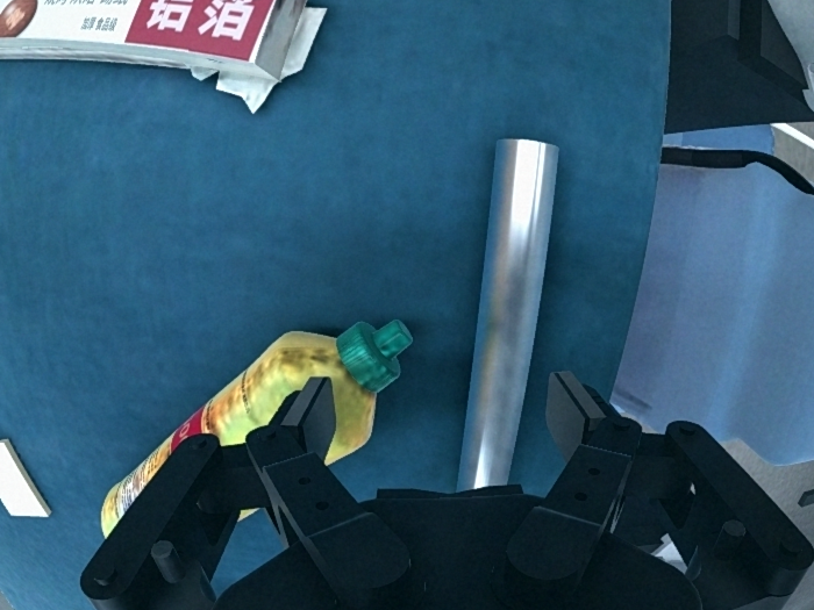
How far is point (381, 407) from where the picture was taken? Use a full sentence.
Point (381, 407) is at a depth of 228 mm.

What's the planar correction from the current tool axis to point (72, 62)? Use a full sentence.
The horizontal and vertical correction to target point (72, 62) is 212 mm left and 171 mm up.

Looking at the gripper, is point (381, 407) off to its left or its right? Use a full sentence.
The side of the gripper that point (381, 407) is on is the left.

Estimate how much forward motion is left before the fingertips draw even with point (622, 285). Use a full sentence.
Moving straight along its axis, the tool tip reaches the level of point (622, 285) after 72 mm.

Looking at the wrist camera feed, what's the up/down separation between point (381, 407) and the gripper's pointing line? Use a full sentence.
Relative to where the jaws point in the wrist view, point (381, 407) is 40 mm down.

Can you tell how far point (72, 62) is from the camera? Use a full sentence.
Point (72, 62) sits 148 mm from the camera.

